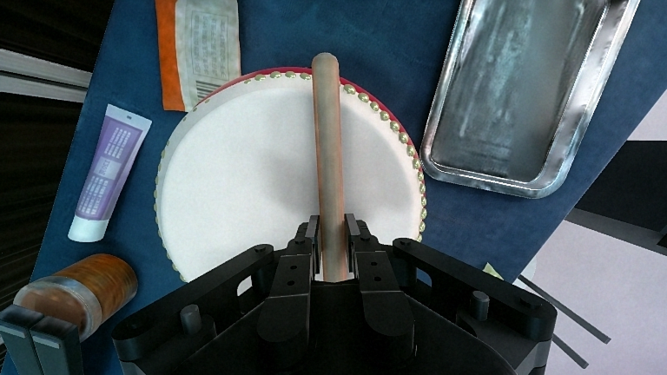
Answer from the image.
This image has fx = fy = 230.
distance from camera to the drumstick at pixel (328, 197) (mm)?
139 mm
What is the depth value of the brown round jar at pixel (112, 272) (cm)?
28.6 cm
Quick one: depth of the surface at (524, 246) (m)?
0.313 m
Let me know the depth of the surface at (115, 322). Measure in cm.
32.8 cm
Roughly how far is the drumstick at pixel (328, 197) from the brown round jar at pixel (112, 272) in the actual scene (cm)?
32.3 cm
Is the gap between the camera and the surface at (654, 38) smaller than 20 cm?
nope
